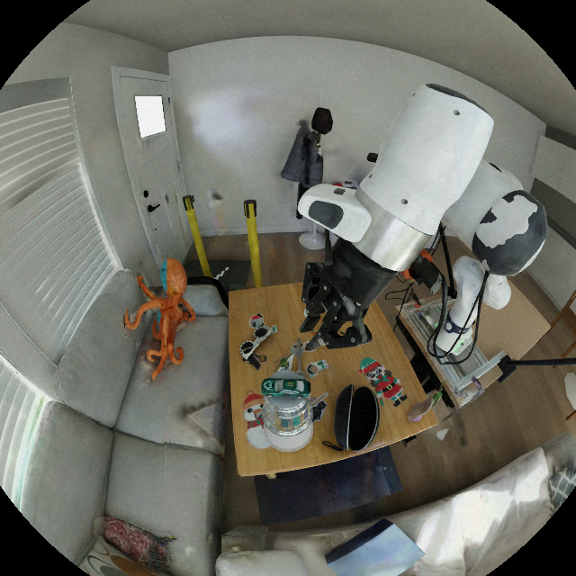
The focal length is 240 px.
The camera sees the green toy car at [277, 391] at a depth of 0.317 m.
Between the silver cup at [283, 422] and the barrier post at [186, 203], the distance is 1.634 m.
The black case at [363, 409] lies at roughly 0.521 m from the camera.
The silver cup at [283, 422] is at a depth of 0.341 m.
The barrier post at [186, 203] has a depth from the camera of 1.557 m.
